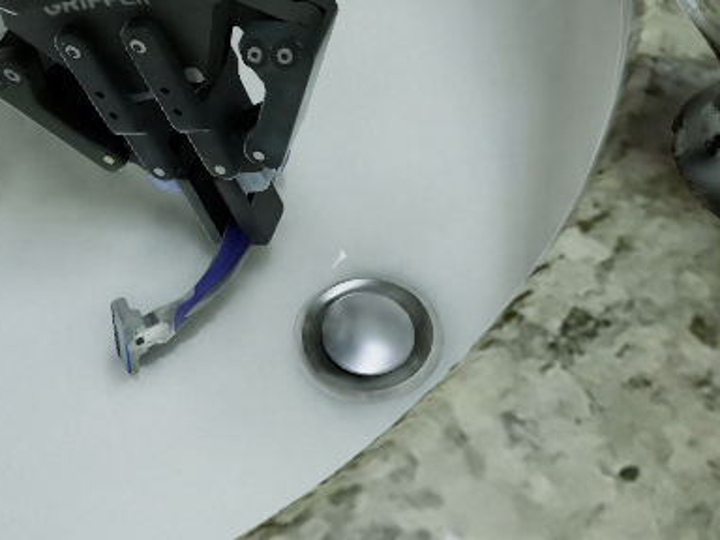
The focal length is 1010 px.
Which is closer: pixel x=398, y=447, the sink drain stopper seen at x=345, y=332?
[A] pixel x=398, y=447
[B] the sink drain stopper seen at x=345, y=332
A
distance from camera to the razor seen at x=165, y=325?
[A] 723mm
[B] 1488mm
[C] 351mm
C
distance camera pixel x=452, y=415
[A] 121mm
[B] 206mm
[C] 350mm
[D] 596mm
B
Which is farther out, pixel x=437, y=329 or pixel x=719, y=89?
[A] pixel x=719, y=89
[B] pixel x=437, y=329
B
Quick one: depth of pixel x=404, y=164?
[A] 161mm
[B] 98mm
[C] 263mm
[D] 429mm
D
